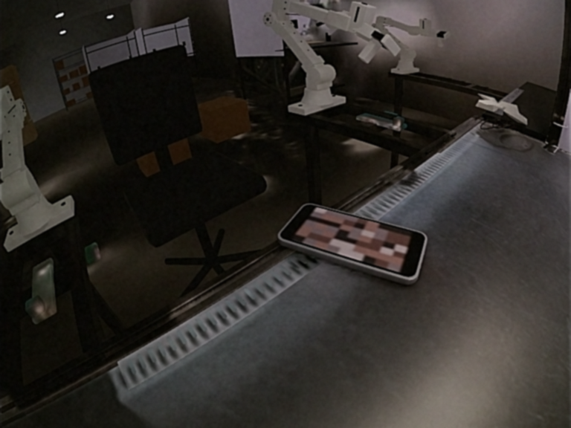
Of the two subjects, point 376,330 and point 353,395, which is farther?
point 376,330

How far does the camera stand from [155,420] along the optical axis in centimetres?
17.1

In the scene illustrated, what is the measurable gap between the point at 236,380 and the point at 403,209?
277 mm

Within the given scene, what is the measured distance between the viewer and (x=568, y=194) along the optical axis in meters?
0.336

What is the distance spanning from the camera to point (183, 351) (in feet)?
0.732

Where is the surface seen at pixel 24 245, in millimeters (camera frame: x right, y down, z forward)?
(-464, 56, 375)

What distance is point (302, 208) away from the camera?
358 millimetres

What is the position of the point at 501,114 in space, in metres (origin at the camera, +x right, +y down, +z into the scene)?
(0.632, -0.291, 0.666)

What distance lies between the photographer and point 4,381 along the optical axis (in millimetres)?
175

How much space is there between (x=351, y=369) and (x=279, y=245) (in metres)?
0.160

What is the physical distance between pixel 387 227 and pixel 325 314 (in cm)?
12.9

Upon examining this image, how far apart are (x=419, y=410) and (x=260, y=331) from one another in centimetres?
14.5

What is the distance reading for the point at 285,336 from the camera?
23.1 centimetres

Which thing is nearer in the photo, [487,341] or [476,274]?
[487,341]

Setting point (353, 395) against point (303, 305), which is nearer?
point (353, 395)

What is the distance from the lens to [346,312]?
0.244 metres

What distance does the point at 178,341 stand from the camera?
23.2 cm
